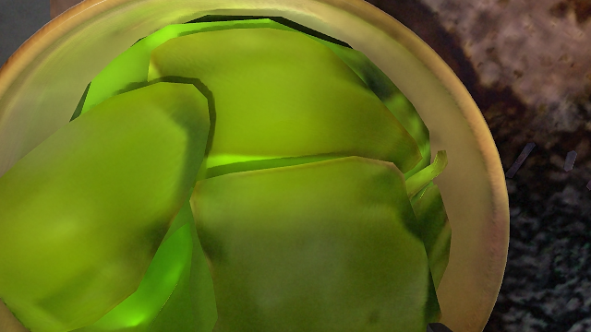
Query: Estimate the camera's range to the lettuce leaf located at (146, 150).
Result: ~0.106 metres
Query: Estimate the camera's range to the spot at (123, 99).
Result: ~0.105 metres
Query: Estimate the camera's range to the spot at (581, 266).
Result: ~0.179 metres
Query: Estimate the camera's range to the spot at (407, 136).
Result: ~0.113 metres
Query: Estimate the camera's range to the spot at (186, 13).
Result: ~0.128 metres
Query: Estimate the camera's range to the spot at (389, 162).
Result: ~0.112 metres
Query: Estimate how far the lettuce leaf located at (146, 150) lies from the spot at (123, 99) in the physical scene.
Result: ~0.011 metres
